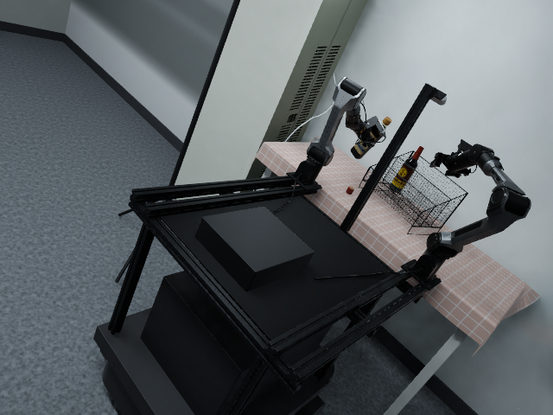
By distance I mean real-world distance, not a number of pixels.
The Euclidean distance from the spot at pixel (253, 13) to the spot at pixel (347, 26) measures 0.47 meters.
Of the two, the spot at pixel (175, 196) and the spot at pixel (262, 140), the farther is the spot at pixel (262, 140).
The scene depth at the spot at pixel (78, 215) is 2.19 meters.
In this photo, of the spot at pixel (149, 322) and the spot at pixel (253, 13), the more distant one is the spot at pixel (253, 13).
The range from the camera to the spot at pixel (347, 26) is 2.10 meters.
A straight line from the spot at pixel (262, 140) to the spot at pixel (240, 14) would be 0.65 meters long.
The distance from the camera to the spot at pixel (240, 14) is 2.18 meters.
